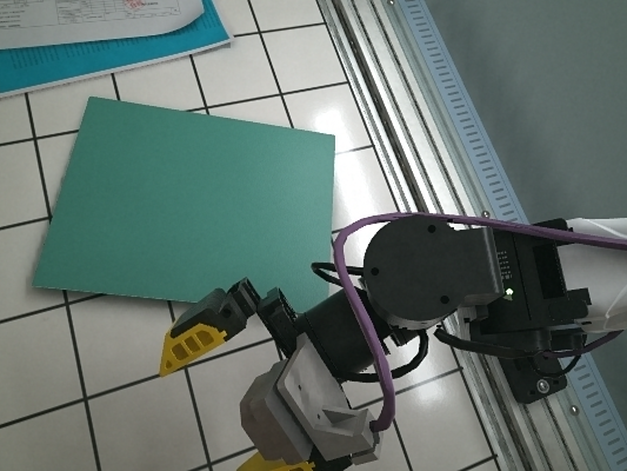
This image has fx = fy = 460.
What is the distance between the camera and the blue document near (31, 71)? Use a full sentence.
Along the camera's viewing axis, the blue document near (31, 71) is 552 mm out.
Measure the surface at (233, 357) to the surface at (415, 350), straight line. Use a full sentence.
The distance separating the surface at (233, 357) and the surface at (415, 350) is roughly 211 mm.
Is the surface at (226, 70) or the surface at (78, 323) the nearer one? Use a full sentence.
Of the two, the surface at (226, 70) and the surface at (78, 323), the one nearest the camera is the surface at (78, 323).
